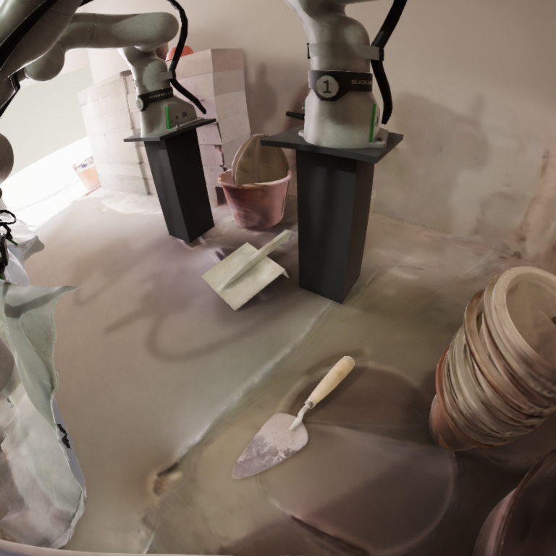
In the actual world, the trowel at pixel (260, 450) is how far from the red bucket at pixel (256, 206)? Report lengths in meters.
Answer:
Somewhere around 0.784m.
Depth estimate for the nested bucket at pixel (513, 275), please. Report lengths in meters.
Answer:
About 0.322m.
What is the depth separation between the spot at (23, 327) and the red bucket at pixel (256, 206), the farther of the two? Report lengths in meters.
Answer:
0.684m.
